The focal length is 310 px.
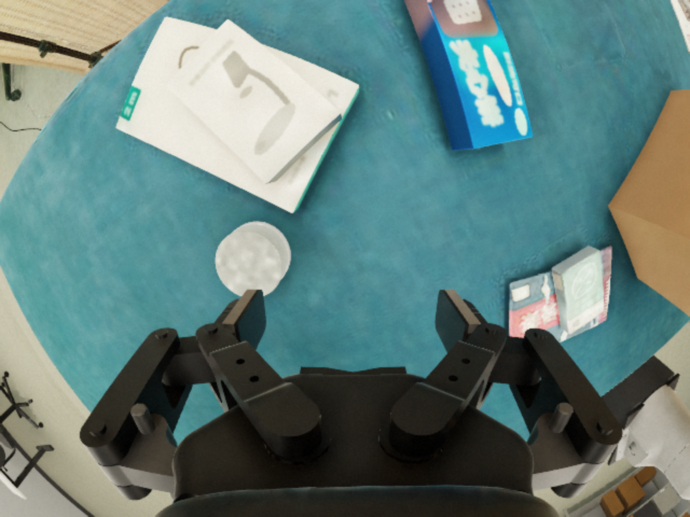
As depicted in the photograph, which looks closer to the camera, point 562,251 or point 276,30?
point 276,30

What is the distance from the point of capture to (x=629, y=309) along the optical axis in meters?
0.284

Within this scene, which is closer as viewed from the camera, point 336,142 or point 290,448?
point 290,448

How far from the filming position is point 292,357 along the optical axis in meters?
0.301

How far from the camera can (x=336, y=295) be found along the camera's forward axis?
10.98 inches

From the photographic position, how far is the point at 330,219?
25.8 cm

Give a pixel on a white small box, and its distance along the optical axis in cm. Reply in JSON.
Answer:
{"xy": [252, 86], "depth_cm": 17.4}

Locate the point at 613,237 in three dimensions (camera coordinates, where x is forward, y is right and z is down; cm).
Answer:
(25.6, 30.6, -2.4)

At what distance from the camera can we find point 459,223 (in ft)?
0.842

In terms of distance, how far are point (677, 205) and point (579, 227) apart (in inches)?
4.46

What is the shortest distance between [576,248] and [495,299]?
10.9 centimetres

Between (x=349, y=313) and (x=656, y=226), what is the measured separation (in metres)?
0.305

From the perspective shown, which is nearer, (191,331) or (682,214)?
(682,214)

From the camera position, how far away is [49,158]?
235 millimetres

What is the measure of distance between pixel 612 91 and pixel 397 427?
1.254 ft

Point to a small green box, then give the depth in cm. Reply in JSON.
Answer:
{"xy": [587, 296], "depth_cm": 24.2}

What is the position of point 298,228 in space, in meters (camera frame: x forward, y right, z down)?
(0.260, -0.040, -0.025)

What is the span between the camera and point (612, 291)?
0.276 meters

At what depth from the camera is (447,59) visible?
0.173 meters
